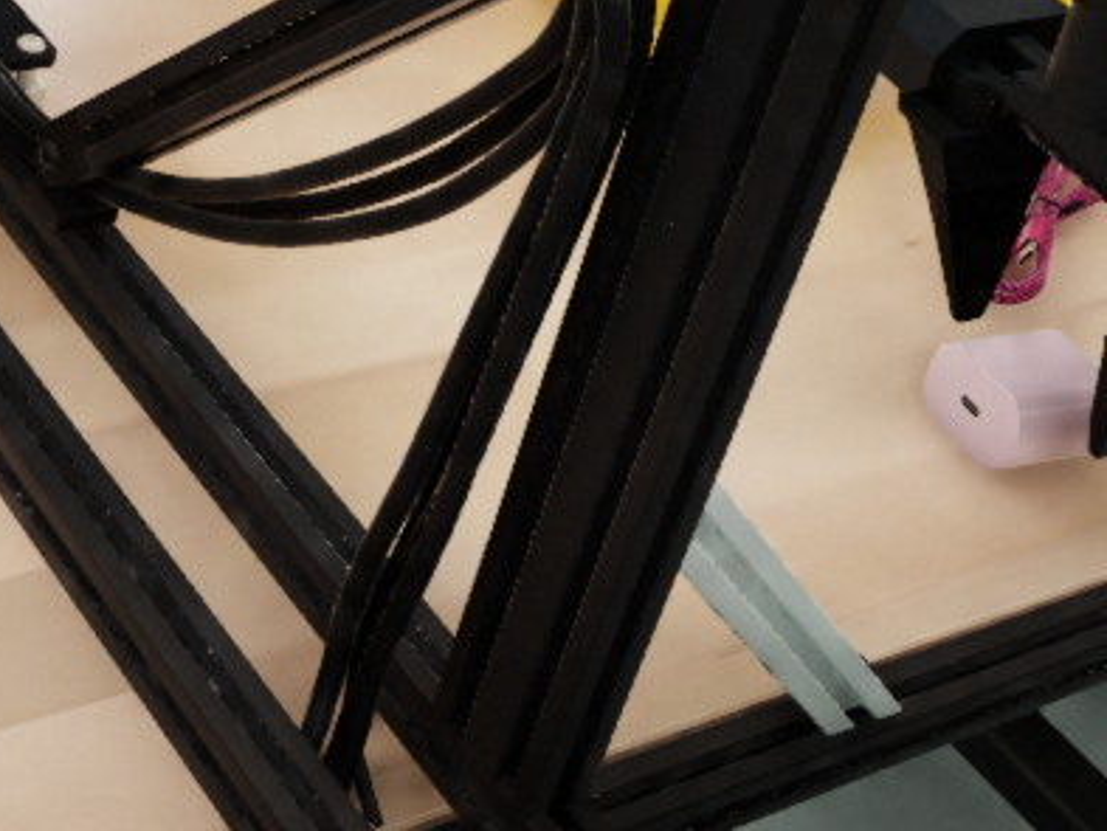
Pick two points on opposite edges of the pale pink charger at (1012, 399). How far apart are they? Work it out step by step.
Real size ≈ 4.3 cm
Edge pixels: (1004, 335), (1022, 464)
Size in pixels = √((1022 - 1004)² + (464 - 335)²) = 130 px
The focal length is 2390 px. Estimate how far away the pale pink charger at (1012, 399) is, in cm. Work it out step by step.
Distance = focal length × real size / size in pixels = 2390 × 4.3 / 130 = 79.1 cm
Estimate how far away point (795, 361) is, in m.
0.774
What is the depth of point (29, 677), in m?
0.584
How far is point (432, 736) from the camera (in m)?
0.590
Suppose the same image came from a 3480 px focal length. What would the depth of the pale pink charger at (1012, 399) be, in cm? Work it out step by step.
Distance = focal length × real size / size in pixels = 3480 × 4.3 / 130 = 115.1 cm
